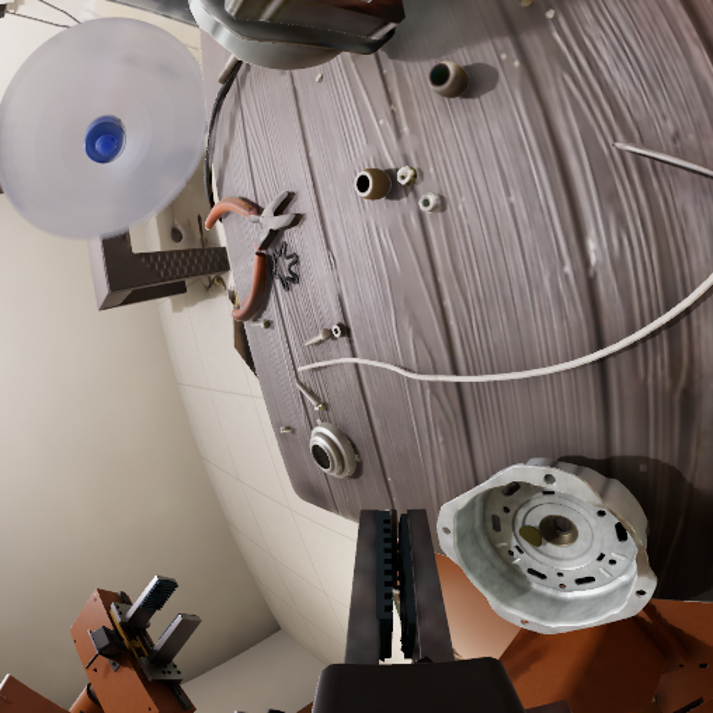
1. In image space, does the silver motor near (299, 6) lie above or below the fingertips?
Above.
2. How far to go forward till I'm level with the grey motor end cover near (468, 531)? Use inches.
~1.7 in.
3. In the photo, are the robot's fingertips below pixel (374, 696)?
No.
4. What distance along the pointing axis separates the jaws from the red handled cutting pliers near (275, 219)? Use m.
~0.153 m.
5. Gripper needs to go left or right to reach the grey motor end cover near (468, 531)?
Right.
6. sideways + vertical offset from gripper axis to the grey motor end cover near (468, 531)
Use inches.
1.5 in right, 1.8 in down.
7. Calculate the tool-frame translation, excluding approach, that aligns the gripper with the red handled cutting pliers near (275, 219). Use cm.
7.0 cm left, 9.6 cm up.
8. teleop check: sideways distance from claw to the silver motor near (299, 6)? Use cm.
3.3 cm left.
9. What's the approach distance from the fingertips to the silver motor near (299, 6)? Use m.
~0.040 m.
